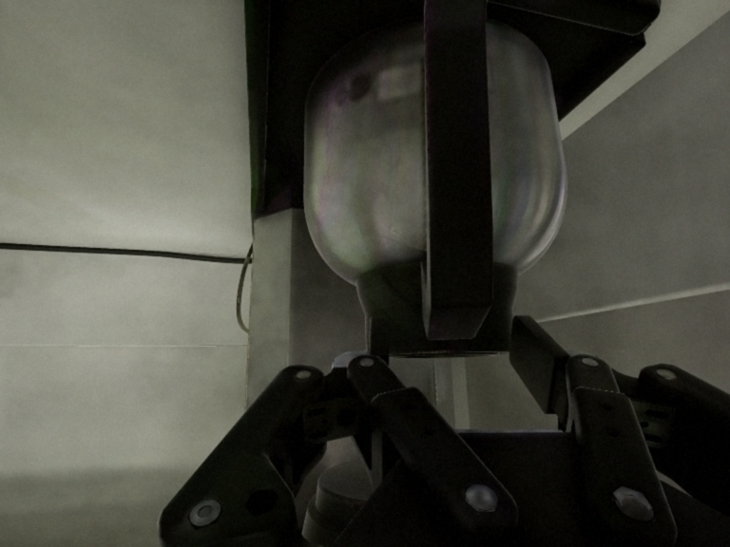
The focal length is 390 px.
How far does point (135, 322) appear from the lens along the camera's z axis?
0.622 meters

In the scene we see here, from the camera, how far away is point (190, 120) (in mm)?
308

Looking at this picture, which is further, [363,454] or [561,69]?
[561,69]

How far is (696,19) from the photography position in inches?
8.90

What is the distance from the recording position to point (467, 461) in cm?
7.6

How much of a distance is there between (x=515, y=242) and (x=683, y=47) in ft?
0.585

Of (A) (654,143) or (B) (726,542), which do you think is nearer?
(B) (726,542)

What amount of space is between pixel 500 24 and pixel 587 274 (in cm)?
19.9

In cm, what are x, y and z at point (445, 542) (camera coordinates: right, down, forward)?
(1.4, 4.5, 6.6)

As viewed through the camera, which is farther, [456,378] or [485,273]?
[456,378]

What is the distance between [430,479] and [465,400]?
13.52 inches

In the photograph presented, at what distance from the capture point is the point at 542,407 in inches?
5.34

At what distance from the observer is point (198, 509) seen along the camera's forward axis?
0.070 m

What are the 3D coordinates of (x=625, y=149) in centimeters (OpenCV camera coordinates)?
(18.6, -8.9, 28.2)

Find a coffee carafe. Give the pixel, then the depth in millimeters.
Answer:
[446, 123], 141 millimeters

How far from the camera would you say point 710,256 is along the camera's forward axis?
225mm

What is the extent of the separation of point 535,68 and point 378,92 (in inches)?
3.44

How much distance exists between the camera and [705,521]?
70 mm
